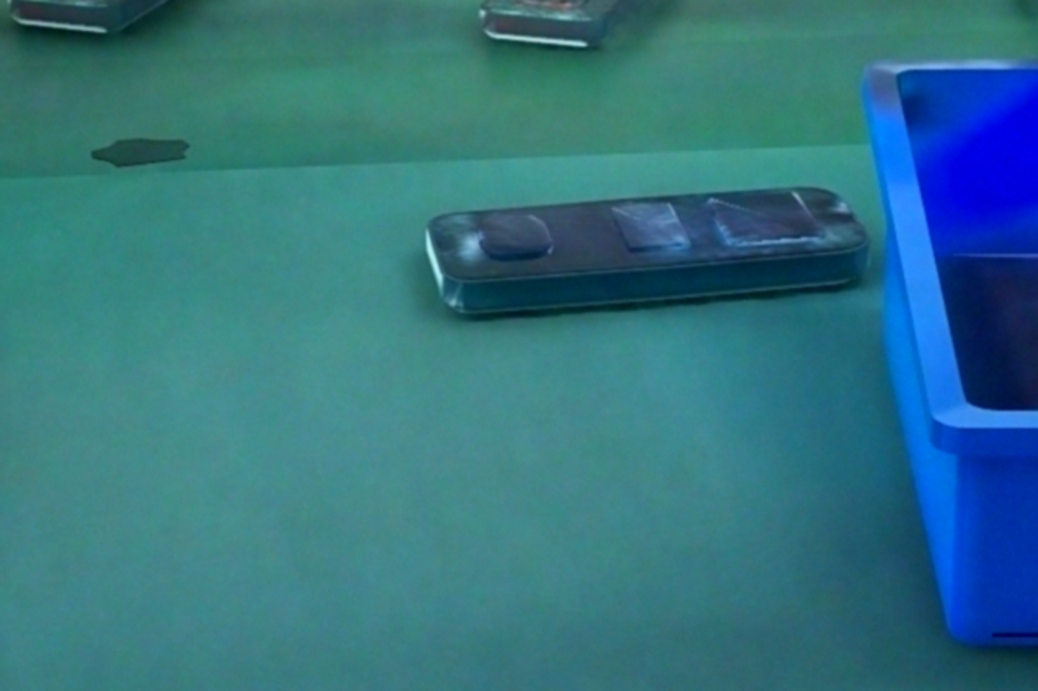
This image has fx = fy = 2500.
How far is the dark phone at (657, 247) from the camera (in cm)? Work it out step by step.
Real size: about 11.7 cm
Endpoints: (431, 264), (868, 232)
Apparent size = sqrt((868 - 431)^2 + (264 - 232)^2) = 438 px
Depth = focal length * real size / apparent size = 2500 * 11.7 / 438 = 66.8 cm
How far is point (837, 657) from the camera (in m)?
0.502
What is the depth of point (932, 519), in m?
0.534
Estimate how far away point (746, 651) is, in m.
0.504
